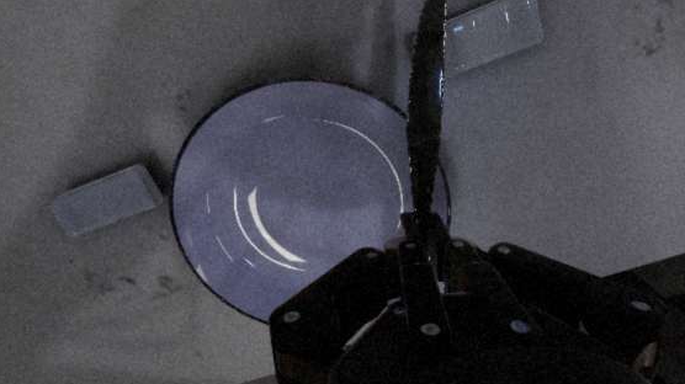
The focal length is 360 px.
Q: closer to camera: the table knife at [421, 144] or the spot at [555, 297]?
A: spot at [555, 297]
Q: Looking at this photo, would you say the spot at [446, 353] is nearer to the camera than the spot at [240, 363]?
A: yes
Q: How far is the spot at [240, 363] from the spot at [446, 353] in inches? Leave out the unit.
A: 11.1
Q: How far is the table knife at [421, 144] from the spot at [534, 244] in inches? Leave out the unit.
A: 6.3
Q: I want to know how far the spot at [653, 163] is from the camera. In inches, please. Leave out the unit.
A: 9.8
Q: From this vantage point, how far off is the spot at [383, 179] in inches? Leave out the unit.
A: 9.6
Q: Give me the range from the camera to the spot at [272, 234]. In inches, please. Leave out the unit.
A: 10.4
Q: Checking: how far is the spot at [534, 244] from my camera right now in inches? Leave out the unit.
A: 10.9
